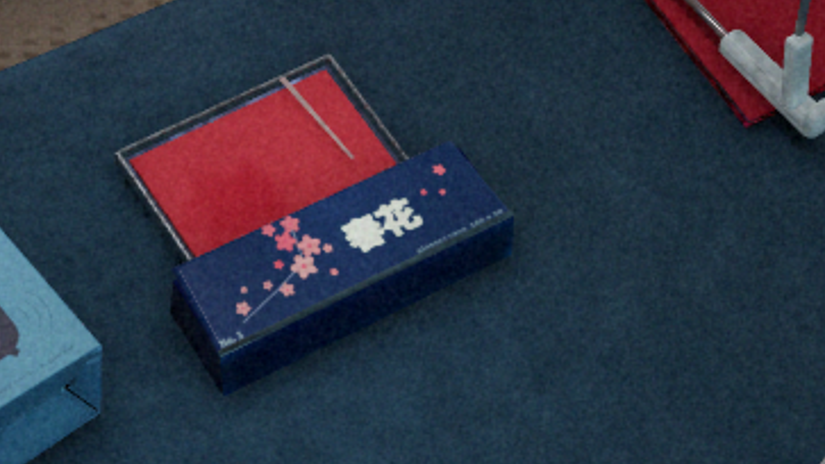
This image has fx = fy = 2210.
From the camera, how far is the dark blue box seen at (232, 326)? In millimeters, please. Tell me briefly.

1027 mm from the camera.

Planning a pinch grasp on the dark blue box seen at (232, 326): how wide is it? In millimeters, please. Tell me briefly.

About 65 mm.

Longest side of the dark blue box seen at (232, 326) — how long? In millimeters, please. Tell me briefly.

Estimated 167 mm.

